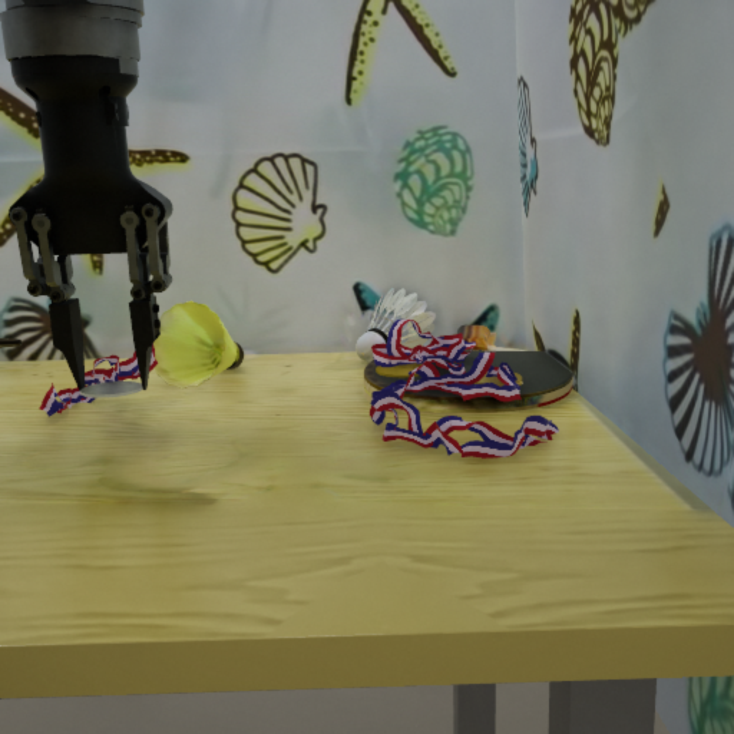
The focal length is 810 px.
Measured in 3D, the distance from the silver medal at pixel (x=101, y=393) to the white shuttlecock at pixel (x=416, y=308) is 334 mm.
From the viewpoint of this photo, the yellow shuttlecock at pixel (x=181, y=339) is 683 mm away.
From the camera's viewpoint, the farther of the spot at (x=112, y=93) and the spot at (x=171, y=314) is the spot at (x=171, y=314).
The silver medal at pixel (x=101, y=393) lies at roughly 507 mm from the camera.
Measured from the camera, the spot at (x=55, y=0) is 424 mm away.
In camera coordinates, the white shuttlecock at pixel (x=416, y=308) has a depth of 754 mm.
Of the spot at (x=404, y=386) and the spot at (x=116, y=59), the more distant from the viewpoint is the spot at (x=404, y=386).
